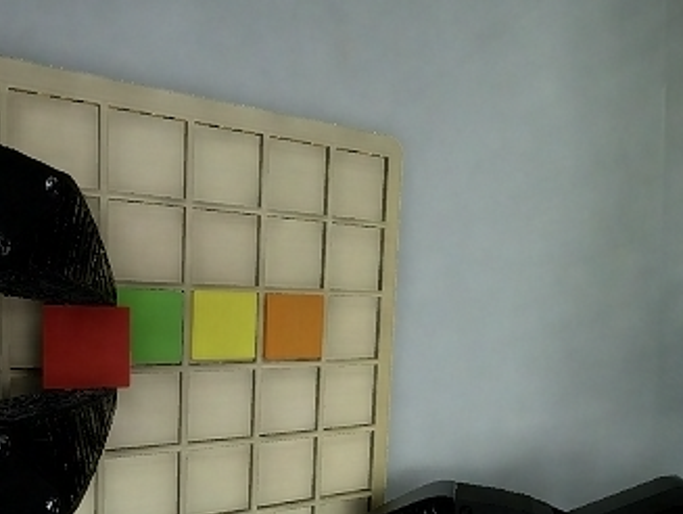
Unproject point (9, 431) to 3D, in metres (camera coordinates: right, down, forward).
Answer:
(-0.067, 0.035, 0.125)

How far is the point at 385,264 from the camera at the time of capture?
27.7cm

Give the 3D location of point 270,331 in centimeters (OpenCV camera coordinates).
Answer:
(-2.7, 2.9, 24.4)

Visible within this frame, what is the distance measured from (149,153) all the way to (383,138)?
99mm

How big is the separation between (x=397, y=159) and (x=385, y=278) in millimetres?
50

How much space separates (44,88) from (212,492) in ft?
0.49

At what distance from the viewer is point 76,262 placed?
0.16 m

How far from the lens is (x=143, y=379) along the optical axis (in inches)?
8.70

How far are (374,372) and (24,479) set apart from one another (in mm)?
168

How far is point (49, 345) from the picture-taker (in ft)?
0.62

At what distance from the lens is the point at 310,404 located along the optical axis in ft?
0.85

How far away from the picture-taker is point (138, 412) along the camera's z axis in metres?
0.22

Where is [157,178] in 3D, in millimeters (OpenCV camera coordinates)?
(-63, -26, 227)

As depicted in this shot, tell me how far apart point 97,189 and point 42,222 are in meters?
0.07

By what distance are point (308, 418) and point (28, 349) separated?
0.11 metres

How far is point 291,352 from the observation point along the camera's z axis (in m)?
0.25

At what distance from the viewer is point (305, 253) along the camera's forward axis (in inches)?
10.19

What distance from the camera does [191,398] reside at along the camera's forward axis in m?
0.23
